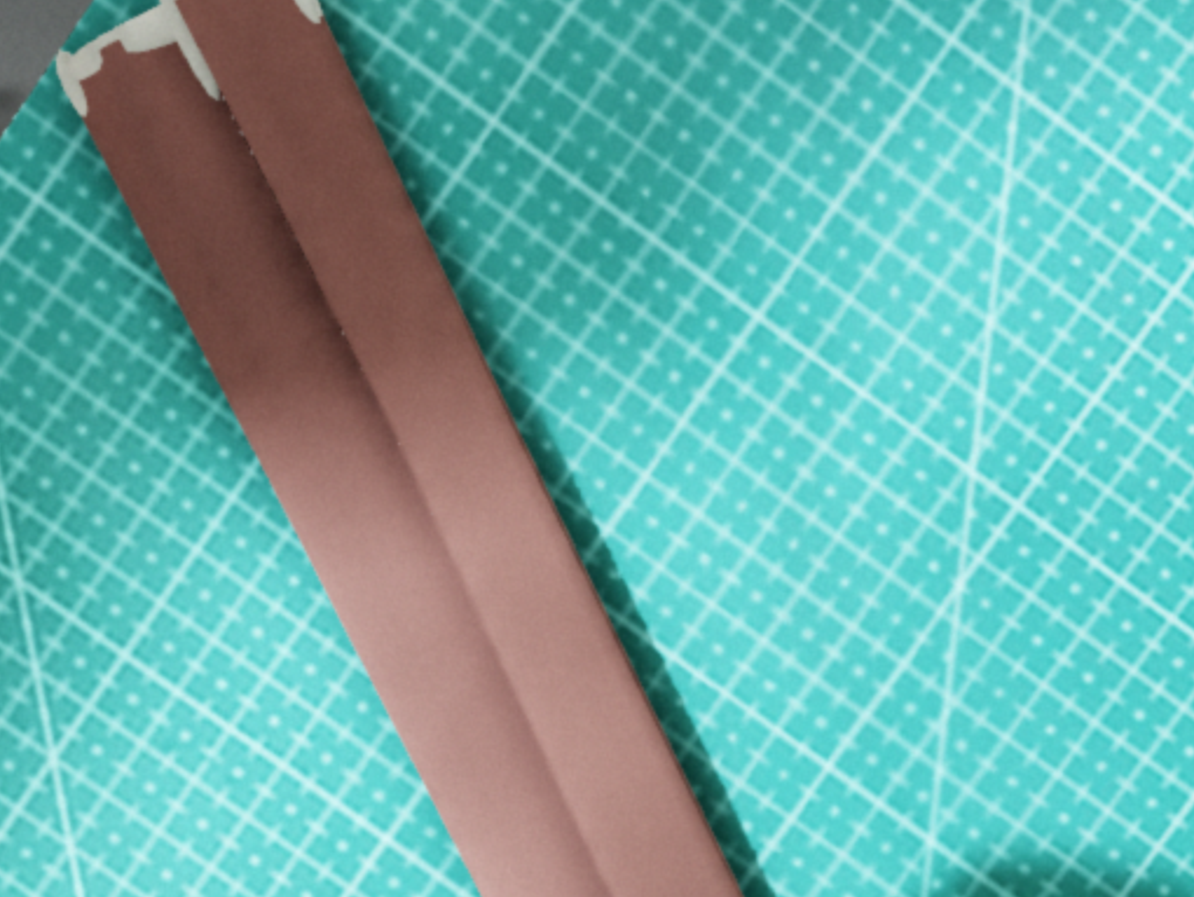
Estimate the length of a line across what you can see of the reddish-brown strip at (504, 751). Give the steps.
True span ≈ 3.6 cm
Endpoints: (428, 791), (641, 682)
Span in pixels = √((641 − 428)² + (791 − 682)²) = 239 px
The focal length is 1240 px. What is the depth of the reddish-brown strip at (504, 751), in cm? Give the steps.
Depth = focal length × true span ÷ span in pixels = 1240 × 3.6 ÷ 239 = 18.7 cm
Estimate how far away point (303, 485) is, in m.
0.18
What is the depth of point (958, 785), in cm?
19.2
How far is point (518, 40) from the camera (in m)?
0.18
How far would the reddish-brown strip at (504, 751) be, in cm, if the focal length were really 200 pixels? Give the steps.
Depth = focal length × true span ÷ span in pixels = 200 × 3.6 ÷ 239 = 3.0 cm
